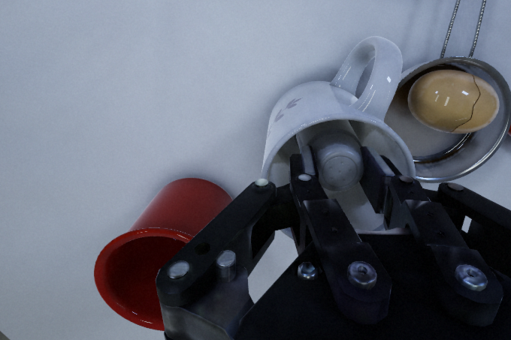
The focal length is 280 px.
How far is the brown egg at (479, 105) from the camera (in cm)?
18.7
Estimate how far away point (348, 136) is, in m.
0.162
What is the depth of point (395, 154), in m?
0.159
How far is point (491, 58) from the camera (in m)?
0.216
